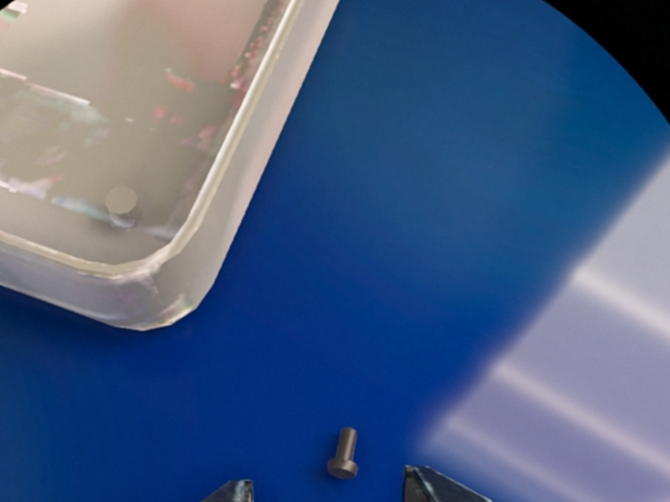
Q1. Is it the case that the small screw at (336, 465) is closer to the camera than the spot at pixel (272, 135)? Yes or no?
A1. Yes.

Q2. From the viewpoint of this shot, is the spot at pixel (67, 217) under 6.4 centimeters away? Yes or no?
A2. No.

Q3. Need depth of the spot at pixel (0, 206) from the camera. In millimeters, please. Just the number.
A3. 144

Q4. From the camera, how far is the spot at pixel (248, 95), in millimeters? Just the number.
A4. 128

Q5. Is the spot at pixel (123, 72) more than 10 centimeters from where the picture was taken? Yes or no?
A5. Yes.

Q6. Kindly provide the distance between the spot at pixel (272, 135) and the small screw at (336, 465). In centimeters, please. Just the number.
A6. 6

